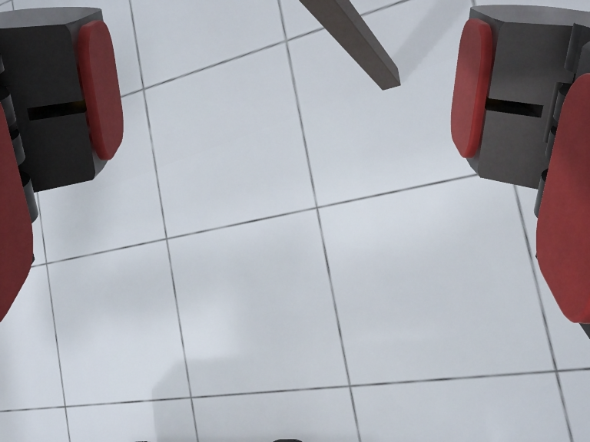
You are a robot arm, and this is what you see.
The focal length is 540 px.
**Question:** what depth is the spot at pixel (x=8, y=89) at
Round it.
**Answer:** 12 cm

**Question:** which of the spot at pixel (x=488, y=8) and the spot at pixel (x=487, y=42) does the camera see from farther away
**Answer:** the spot at pixel (x=488, y=8)

**Question:** Given 10 cm, is the spot at pixel (x=39, y=18) nearer the camera than that? Answer yes or no.
**Answer:** no

**Question:** Quick one: depth of the spot at pixel (x=470, y=41)? Round it.
**Answer:** 14 cm

**Question:** Report the depth value at the spot at pixel (x=23, y=114). Round it.
**Answer:** 12 cm

**Question:** i need the depth for the spot at pixel (x=114, y=133)
Round it.
**Answer:** 15 cm

**Question:** I'm wondering how far the spot at pixel (x=23, y=114) is from the spot at pixel (x=39, y=18). Round it.
**Answer:** 3 cm

**Question:** Distance, the spot at pixel (x=487, y=42) to the spot at pixel (x=488, y=8)? Round it.
**Answer:** 3 cm

